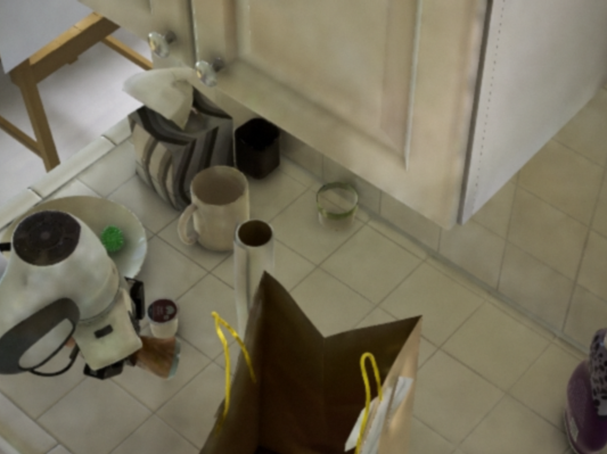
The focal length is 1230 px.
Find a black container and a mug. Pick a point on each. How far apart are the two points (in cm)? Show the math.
Black container: at (257, 146), depth ≈ 195.3 cm
Mug: at (208, 187), depth ≈ 181.6 cm
Difference across the image ≈ 9.5 cm
Depth difference = 195.3 − 181.6 = 13.7 cm
Distance = √(difference across the image² + depth difference²) = √(9.5² + 13.7²) = 16.7 cm
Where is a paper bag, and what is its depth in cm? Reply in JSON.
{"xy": [268, 404], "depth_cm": 151.6}
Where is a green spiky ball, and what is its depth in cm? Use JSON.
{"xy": [108, 237], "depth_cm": 178.1}
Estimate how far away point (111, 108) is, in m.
3.36
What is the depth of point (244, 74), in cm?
129.6
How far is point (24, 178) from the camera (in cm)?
318.7
